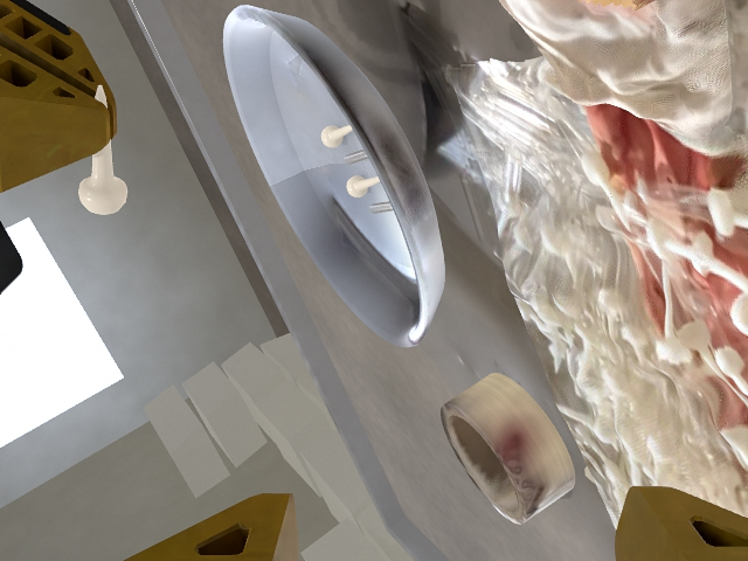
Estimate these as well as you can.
Distance from the fingertips to the point at x=539, y=199: 320 mm.
The side-to-side move that centers the gripper on the point at x=94, y=116 is 99 mm to the left.
Horizontally, the point at x=324, y=62 is offset from the gripper to the left.
Along the tool axis, the point at x=324, y=62 sits beyond the tool tip by 392 mm.
Along the tool axis, the point at x=94, y=116 sits beyond the tool tip by 173 mm.
